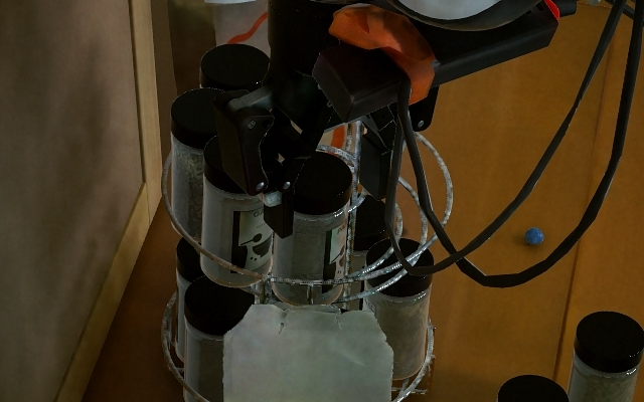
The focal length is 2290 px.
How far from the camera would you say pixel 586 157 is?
1728 millimetres

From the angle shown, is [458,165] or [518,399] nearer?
[518,399]

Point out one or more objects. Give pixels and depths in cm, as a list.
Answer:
- silver spice rack (345,153): 144.1 cm

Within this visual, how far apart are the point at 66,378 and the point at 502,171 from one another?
411mm

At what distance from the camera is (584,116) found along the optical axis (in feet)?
5.795

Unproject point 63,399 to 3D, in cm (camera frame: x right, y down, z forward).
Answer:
(-16.4, 12.7, 145.9)

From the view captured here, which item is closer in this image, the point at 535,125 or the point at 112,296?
the point at 112,296

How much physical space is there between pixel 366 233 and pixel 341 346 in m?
0.149

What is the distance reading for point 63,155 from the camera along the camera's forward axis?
140.2 centimetres

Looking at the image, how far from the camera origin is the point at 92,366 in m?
1.521

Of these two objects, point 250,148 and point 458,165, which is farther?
point 458,165

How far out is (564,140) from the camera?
1742mm

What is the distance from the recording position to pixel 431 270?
112.1 cm

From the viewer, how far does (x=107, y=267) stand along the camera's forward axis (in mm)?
1541

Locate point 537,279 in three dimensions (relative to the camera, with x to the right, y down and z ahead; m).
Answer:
(0.153, 0.056, 1.621)

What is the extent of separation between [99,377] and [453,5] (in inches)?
21.55

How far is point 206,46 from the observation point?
158.0cm

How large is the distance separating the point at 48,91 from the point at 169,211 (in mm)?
108
